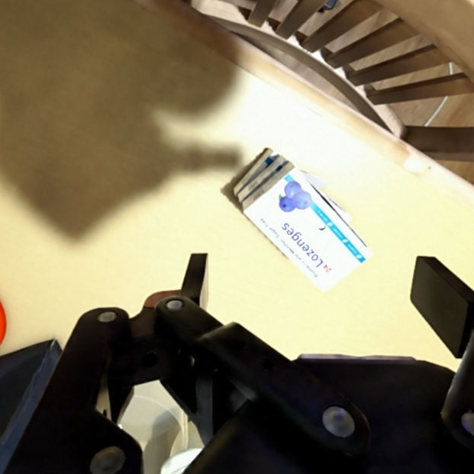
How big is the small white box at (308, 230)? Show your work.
Real size ≈ 12.3 cm
Edges: (264, 184), (349, 272)
Size in the image = sqrt((349 - 264)^2 + (272 - 184)^2) = 122 px
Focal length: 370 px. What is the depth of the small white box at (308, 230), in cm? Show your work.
Depth = focal length * real size / size in the image = 370 * 12.3 / 122 = 37.3 cm
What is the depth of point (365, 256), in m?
0.37
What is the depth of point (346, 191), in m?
0.44
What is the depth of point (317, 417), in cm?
6.8
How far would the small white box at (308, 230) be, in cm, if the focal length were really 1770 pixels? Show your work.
Depth = focal length * real size / size in the image = 1770 * 12.3 / 122 = 178.5 cm
